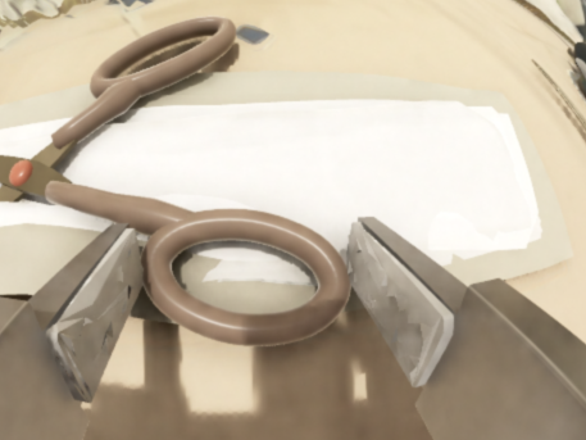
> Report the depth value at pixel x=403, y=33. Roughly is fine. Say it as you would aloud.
sixteen centimetres
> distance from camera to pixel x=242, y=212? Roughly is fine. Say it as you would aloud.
eight centimetres
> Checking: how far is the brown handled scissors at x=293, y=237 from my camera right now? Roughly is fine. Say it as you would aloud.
seven centimetres
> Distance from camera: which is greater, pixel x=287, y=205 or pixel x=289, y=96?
pixel x=289, y=96
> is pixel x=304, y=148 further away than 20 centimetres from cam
nope
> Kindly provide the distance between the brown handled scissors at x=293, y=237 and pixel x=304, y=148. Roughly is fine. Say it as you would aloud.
four centimetres
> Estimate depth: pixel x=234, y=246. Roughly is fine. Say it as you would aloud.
eight centimetres
